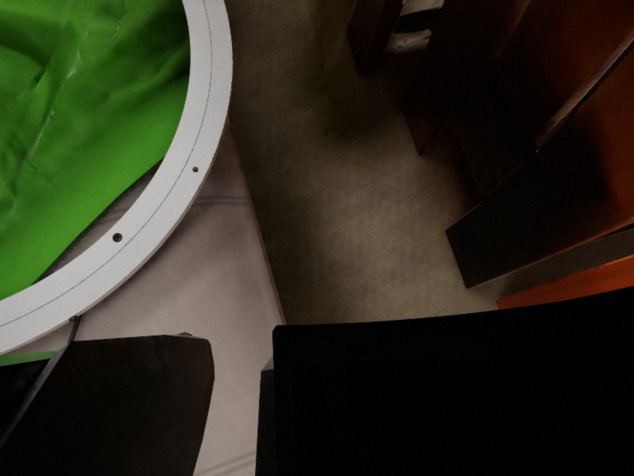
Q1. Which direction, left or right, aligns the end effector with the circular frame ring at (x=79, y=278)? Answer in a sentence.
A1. To bring the tool in line with the circular frame ring at (x=79, y=278), nudge it left.

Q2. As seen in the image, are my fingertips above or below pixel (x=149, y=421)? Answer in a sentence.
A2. The fingertips appear above pixel (x=149, y=421) in the image.

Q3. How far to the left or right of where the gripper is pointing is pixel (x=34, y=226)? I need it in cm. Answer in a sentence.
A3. In the left-right direction, pixel (x=34, y=226) is displaced from the claw by 17.5 cm left.

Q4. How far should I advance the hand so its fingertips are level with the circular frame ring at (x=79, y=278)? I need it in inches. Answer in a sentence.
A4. In the gripper's forward direction, the gap from the tips to the circular frame ring at (x=79, y=278) measures 6.0 in.

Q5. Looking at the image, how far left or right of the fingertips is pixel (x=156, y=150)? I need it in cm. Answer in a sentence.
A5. Lining my fingers up with pixel (x=156, y=150) takes a sideways move of 9.6 cm left.

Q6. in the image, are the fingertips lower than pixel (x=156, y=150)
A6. Yes.

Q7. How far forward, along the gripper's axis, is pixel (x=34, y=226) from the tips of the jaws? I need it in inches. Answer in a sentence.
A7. Along the tool axis, pixel (x=34, y=226) sits beyond the tool tip by 7.9 in.

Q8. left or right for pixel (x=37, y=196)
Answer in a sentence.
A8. From the hand's current position, pixel (x=37, y=196) is to the left.

